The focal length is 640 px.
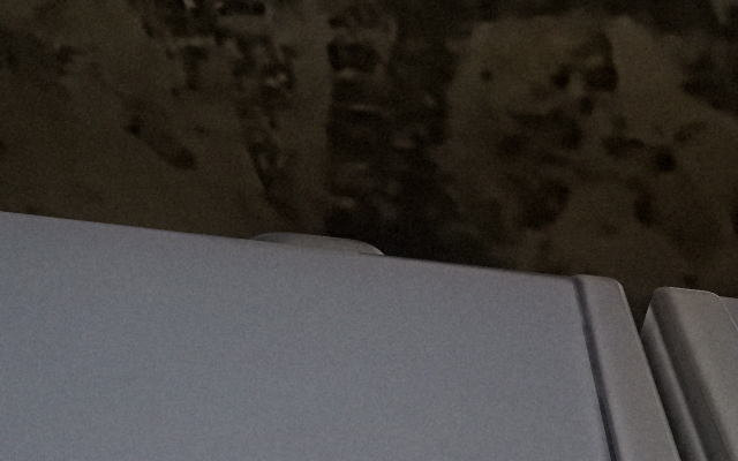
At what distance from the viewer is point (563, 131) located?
0.772ft

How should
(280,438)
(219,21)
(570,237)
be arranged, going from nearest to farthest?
1. (280,438)
2. (219,21)
3. (570,237)

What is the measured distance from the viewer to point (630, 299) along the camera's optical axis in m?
0.266

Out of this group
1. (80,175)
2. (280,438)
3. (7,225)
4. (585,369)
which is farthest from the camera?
(80,175)

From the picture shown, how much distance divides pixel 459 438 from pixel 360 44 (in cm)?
14.7

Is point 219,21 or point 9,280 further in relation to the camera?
point 219,21

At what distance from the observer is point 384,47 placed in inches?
9.07

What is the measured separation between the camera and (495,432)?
139 mm

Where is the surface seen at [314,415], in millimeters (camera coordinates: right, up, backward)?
(-12, -41, -141)

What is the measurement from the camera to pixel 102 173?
27.5cm

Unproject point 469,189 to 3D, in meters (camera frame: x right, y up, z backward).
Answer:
(0.040, 0.016, -0.252)

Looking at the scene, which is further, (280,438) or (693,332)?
(693,332)

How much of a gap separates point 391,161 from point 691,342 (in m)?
0.126

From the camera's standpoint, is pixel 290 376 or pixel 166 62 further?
pixel 166 62

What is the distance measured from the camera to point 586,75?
0.224 meters

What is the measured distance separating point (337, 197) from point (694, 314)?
0.139m

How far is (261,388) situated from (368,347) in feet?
0.095

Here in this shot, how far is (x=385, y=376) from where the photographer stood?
152mm

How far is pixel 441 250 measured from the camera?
0.880 ft

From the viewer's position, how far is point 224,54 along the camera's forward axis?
0.790ft

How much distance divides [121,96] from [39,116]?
1.57 inches

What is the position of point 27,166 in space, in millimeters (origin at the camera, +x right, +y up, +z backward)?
(-149, 28, -279)

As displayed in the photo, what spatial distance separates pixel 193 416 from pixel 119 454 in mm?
16
